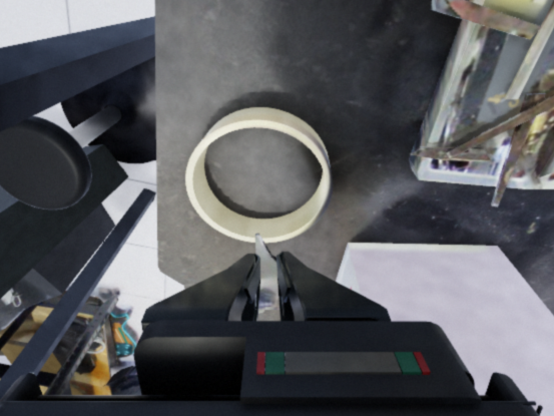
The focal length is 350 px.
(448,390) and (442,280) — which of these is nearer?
(448,390)

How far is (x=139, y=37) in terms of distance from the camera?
1.662 feet

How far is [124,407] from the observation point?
0.200ft

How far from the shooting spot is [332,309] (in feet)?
0.28

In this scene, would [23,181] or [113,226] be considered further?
[113,226]

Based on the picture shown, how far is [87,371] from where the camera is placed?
5.103ft

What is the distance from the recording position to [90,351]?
56.28 inches

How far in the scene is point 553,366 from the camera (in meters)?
0.18

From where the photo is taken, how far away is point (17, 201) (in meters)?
0.82

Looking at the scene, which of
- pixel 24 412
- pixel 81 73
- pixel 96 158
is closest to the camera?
pixel 24 412

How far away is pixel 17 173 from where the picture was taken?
0.71 m

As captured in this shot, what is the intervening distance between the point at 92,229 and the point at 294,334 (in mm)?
1314

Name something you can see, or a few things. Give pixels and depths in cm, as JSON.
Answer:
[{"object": "thin brown strip", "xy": [490, 15], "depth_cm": 16.7}, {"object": "masking tape roll", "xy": [237, 227], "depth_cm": 25.8}]

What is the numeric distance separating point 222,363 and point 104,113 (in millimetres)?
1040

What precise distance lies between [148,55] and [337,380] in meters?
0.62

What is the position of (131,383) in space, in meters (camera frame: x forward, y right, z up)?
(1.709, -0.723, -0.874)

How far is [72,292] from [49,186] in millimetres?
264

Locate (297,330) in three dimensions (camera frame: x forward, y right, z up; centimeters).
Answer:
(7.6, 0.4, -2.7)
